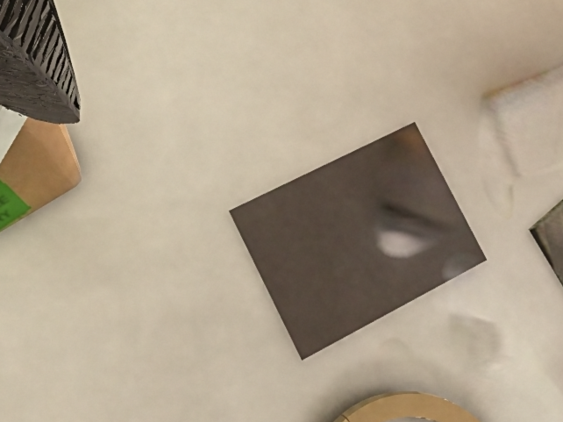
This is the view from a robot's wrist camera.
Measured across, the dark rectangular sheet at (351, 211) comes to 10.8 cm.
The range from the camera to the dark rectangular sheet at (351, 211) is 34.1 cm.
